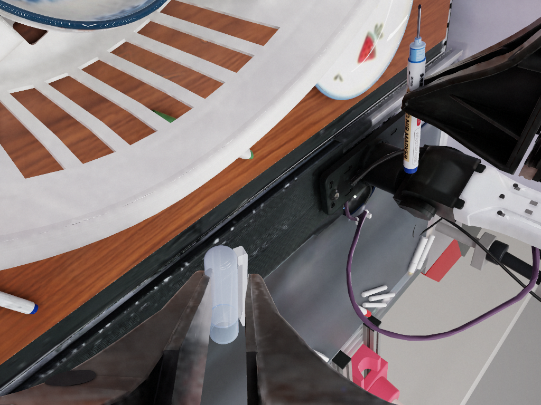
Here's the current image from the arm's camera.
Query: Say the depth of the white pen at (29,305). (in metres) Just the number.
Result: 0.30
Query: Say the depth of the white basket at (110,205). (in metres) Just the number.
Result: 0.15
Query: Say the depth of point (136,318). (in metres) Just the number.
Result: 0.40
Query: Say the depth of point (509,27). (in metres) Just the number.
Result: 0.62
Query: Say the depth of point (85,235). (in metres) Just the number.
Result: 0.14
